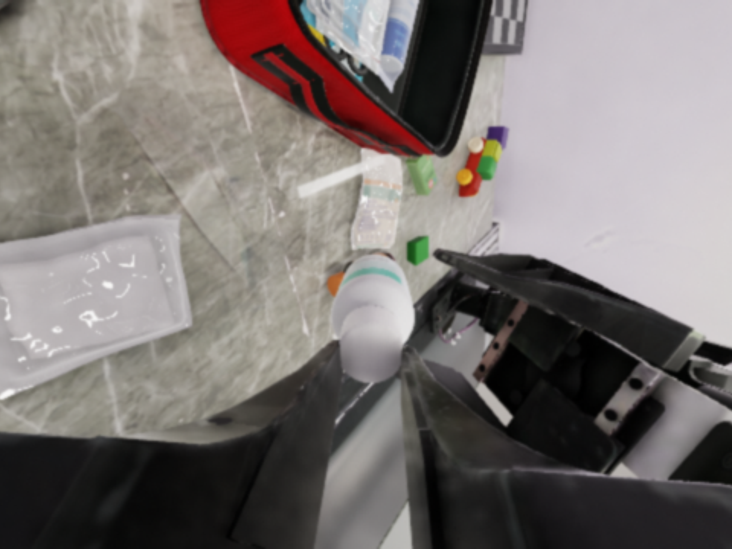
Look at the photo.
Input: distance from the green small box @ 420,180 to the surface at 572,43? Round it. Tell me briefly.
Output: 46 centimeters or so.
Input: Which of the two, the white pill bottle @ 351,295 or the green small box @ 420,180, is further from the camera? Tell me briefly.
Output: Looks like the green small box.
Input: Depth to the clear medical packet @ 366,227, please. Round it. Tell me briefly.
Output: Depth: 41 centimeters.
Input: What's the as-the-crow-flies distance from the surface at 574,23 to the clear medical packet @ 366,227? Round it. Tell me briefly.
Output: About 60 centimeters, straight-line.
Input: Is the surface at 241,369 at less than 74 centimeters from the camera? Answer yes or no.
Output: yes
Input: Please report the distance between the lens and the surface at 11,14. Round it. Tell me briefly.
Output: 17 centimeters from the camera.
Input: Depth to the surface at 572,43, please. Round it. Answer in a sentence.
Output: The depth is 61 centimeters.
